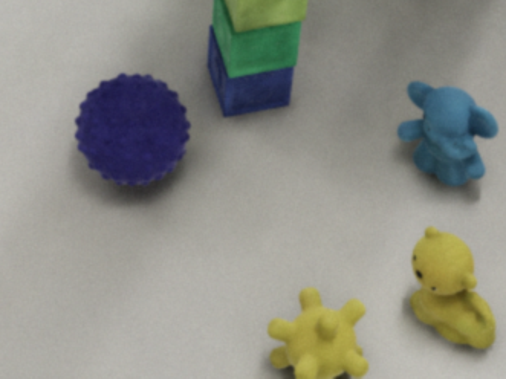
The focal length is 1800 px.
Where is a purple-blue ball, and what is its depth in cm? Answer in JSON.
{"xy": [141, 126], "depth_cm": 130.6}
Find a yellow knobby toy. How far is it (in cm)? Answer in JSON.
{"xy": [314, 347], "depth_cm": 124.0}
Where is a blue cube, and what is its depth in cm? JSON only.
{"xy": [260, 92], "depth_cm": 139.3}
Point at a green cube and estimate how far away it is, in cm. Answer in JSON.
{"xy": [256, 46], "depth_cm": 134.2}
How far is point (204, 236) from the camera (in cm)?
134.4
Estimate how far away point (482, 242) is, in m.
1.36
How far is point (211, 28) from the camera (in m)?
1.39
